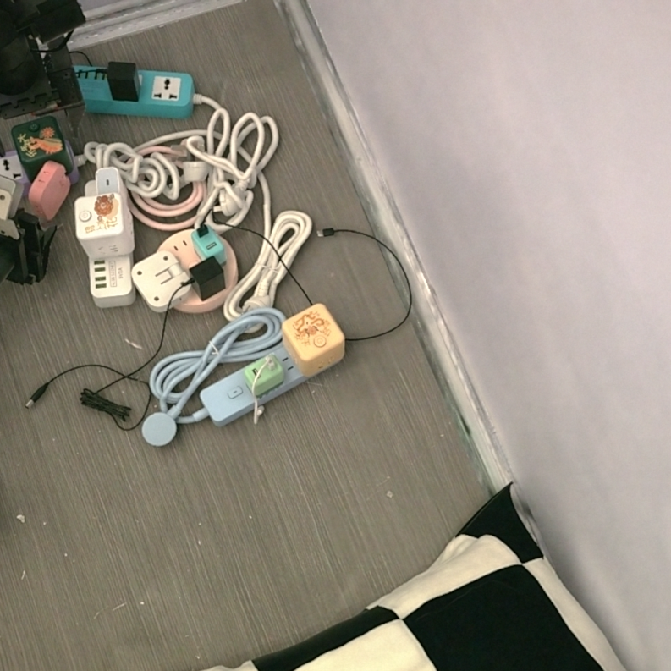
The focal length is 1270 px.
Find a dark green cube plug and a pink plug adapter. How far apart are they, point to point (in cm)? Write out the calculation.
Dark green cube plug: pixel (30, 134), depth ≈ 153.0 cm
Pink plug adapter: pixel (42, 193), depth ≈ 150.9 cm
Difference in the image plane ≈ 7.5 cm
Depth difference = 153.0 − 150.9 = 2.1 cm
Total distance = √(difference in the image plane² + depth difference²) = √(7.5² + 2.1²) = 7.8 cm
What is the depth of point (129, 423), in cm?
149.6
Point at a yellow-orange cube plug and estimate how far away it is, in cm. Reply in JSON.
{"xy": [307, 344], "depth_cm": 144.6}
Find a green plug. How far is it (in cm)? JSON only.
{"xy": [260, 378], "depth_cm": 144.3}
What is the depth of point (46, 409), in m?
1.50
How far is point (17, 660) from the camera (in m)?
1.39
